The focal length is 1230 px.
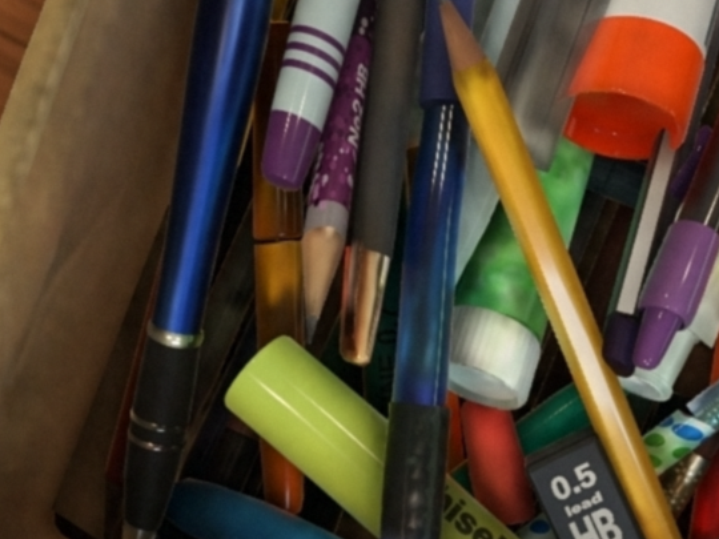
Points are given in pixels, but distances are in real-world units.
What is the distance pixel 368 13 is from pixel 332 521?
10.3 centimetres

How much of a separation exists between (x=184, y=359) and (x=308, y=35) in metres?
0.063

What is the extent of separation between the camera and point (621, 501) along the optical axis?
225mm

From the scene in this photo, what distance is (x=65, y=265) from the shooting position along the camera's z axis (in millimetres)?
215

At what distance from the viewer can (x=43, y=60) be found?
176 millimetres

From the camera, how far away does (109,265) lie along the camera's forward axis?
0.246m

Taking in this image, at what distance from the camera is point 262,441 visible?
0.795 ft

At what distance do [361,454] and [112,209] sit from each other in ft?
0.219

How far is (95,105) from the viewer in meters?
0.204

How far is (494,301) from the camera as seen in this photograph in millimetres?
231

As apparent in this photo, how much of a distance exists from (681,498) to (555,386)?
0.111 feet

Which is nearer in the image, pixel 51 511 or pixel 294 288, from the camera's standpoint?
pixel 294 288

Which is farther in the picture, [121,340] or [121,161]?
[121,340]

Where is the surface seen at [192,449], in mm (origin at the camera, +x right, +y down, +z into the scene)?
(-35, 38, 258)

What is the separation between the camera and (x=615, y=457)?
8.80 inches

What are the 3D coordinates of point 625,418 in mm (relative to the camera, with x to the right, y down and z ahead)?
(48, 27, 222)

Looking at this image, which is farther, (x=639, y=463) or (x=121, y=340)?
(x=121, y=340)
